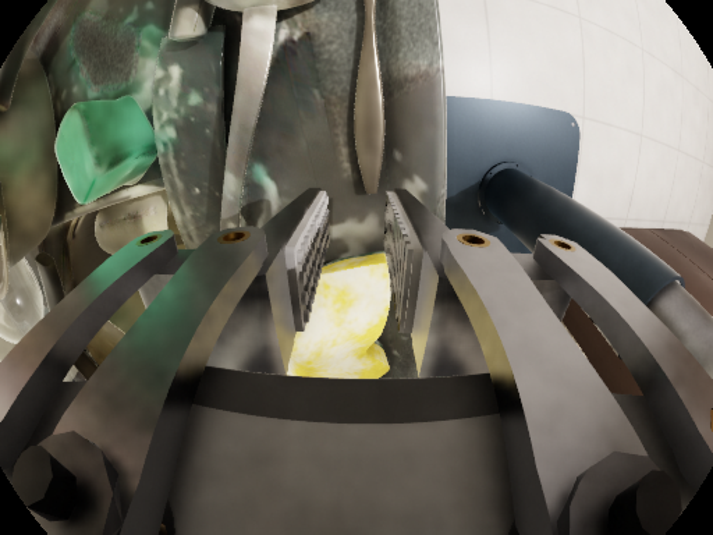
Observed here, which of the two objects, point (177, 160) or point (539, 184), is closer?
point (177, 160)

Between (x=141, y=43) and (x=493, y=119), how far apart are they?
0.76m

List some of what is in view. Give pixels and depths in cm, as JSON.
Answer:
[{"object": "teaspoon", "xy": [365, 112], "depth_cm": 10.9}, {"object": "green block", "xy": [98, 152], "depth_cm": 8.1}, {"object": "steel ladle", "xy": [256, 42], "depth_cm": 8.0}]

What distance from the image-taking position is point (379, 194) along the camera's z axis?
0.13m

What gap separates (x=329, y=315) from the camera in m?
0.14

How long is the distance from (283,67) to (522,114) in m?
0.76

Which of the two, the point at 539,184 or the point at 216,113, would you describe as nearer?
the point at 216,113

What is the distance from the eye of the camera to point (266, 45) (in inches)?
3.20

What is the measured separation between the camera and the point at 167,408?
16mm

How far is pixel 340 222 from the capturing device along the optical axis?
0.14 m

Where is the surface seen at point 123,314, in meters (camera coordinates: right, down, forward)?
(-0.150, 0.030, 0.135)

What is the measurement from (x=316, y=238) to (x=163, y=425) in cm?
6.5

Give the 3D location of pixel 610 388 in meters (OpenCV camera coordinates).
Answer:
(1.009, 0.478, 0.717)

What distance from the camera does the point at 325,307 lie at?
0.14 meters

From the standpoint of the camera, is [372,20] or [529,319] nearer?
[529,319]

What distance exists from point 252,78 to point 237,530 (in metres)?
0.12

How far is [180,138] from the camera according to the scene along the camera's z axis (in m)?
0.11

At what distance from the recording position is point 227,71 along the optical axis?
101 mm
